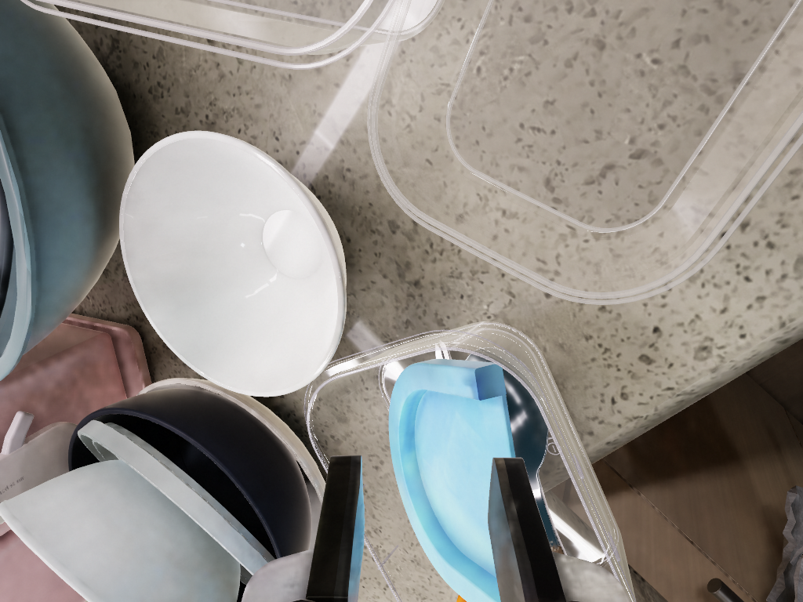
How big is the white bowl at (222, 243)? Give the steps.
Real span ≈ 12.8 cm
Edge pixels: (134, 164), (330, 360)
Apparent span = √((330 - 134)² + (360 - 164)²) = 277 px
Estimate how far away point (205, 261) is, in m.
0.283
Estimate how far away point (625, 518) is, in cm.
40.6
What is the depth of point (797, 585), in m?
0.375
